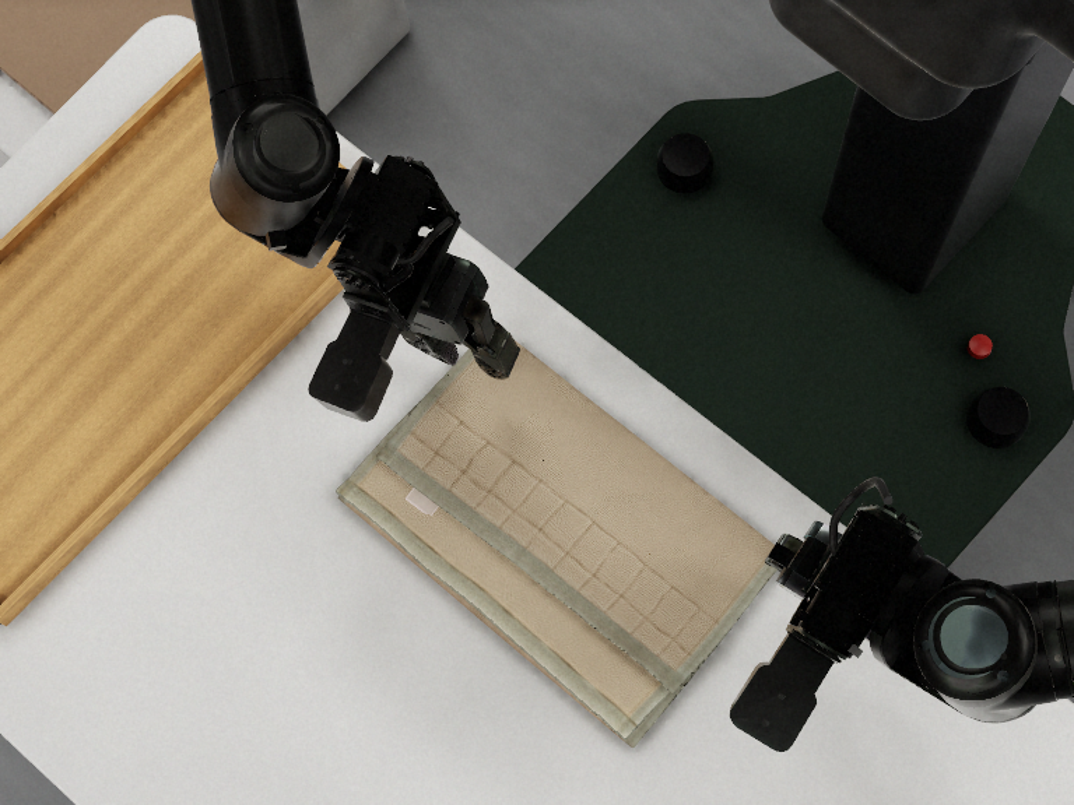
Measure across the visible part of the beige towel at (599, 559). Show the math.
Real size ≈ 33.4 cm
Opposite edges: (416, 404), (711, 653)
Size in the image = √((711 − 416)² + (653 − 404)²) = 386 px
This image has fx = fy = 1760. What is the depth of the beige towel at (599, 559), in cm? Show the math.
Distance = focal length × real size ÷ size in the image = 1760 × 33.4 ÷ 386 = 152.3 cm
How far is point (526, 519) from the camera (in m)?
1.505
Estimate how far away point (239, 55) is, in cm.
123.1
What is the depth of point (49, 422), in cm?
157.0
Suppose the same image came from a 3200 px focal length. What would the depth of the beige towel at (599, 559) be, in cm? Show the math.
Distance = focal length × real size ÷ size in the image = 3200 × 33.4 ÷ 386 = 276.9 cm
